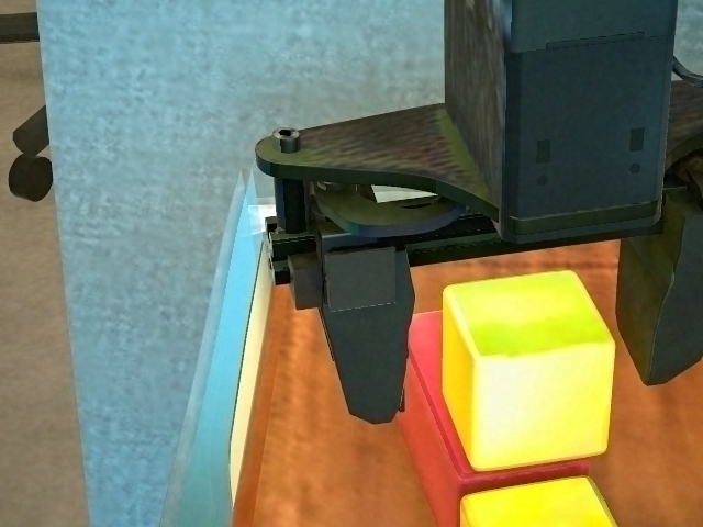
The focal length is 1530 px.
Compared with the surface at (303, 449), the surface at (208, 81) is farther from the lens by 24 cm.
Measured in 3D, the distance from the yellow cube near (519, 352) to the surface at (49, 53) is 36 cm.
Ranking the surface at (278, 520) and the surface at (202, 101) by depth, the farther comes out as the surface at (202, 101).
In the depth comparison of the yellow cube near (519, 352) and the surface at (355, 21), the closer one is the yellow cube near (519, 352).
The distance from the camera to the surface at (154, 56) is 61 cm.
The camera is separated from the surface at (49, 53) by 61 cm.
